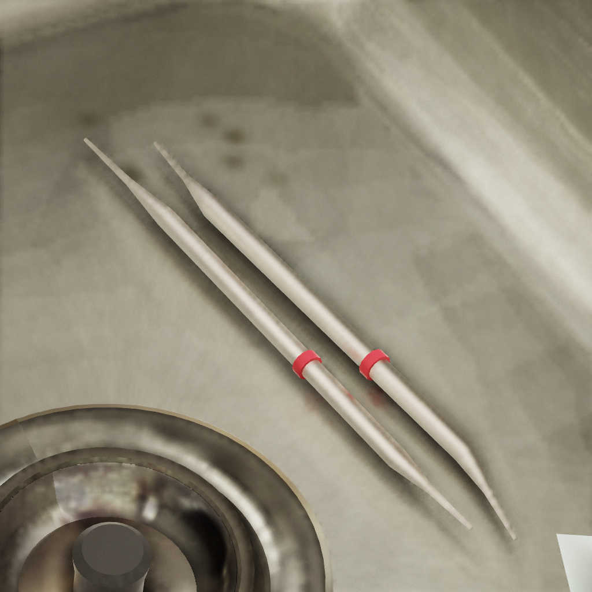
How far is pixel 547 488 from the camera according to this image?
543 mm

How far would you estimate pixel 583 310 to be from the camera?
1.890ft

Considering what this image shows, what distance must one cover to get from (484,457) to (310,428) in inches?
1.65

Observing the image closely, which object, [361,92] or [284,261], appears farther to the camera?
[361,92]

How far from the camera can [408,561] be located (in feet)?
1.742

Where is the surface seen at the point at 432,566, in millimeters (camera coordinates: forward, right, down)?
(530, 31, 61)

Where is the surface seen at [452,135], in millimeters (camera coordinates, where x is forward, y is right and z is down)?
(614, 41, -42)

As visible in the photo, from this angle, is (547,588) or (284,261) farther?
(284,261)

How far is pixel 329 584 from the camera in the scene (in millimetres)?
527

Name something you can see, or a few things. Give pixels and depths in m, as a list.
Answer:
- thin tapered stick [402, 461]: 0.536 m

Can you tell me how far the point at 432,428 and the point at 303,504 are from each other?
0.114 ft

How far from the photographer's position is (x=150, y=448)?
552mm

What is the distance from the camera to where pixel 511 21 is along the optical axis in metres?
0.596

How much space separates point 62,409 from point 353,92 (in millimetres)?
130

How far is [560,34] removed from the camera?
0.577m

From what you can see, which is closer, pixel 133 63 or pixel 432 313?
pixel 432 313

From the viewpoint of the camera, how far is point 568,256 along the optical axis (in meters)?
0.584

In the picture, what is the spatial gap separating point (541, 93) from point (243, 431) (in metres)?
0.118
